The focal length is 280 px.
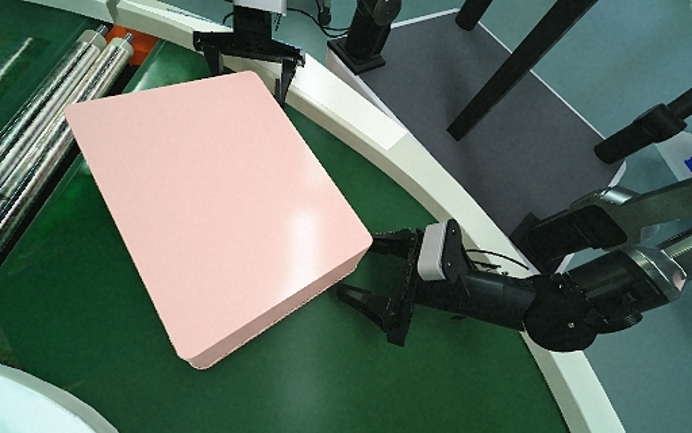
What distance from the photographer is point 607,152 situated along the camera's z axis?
79.4 centimetres

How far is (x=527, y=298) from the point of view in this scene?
28.9 centimetres

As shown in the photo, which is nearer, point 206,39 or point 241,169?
point 241,169

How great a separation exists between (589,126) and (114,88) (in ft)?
4.09

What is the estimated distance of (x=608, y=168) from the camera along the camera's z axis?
809 mm

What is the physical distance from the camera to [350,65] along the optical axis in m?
0.66

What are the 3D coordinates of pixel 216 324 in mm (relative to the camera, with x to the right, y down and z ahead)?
(-113, 94, 244)

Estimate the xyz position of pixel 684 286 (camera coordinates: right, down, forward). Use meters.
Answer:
(0.289, 0.060, 0.239)

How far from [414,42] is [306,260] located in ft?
2.55

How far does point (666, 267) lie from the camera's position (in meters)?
0.24

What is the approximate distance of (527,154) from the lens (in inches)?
28.45

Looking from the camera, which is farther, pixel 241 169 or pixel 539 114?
pixel 539 114

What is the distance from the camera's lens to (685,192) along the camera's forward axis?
0.35 meters

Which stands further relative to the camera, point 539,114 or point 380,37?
point 539,114

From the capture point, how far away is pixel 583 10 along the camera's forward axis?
1.344ft

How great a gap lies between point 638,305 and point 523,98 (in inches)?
30.85

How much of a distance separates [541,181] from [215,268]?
754mm
